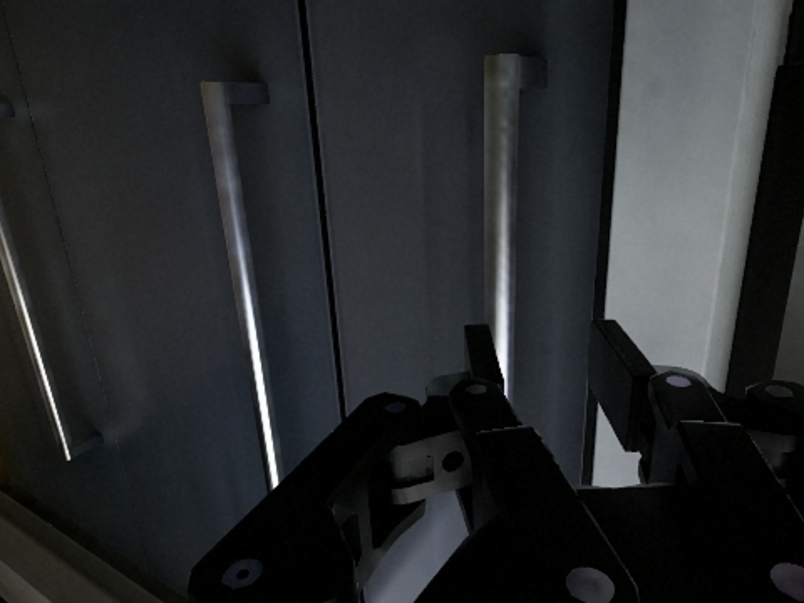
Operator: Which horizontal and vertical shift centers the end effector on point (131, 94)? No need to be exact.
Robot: 9 inches left, 3 inches up
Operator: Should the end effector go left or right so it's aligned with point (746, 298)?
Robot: right
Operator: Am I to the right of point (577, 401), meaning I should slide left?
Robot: no
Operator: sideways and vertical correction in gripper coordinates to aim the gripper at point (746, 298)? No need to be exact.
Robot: 9 inches right, 4 inches down
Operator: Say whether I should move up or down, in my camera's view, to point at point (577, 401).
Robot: down
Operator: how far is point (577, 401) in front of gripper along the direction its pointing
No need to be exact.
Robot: 3 inches
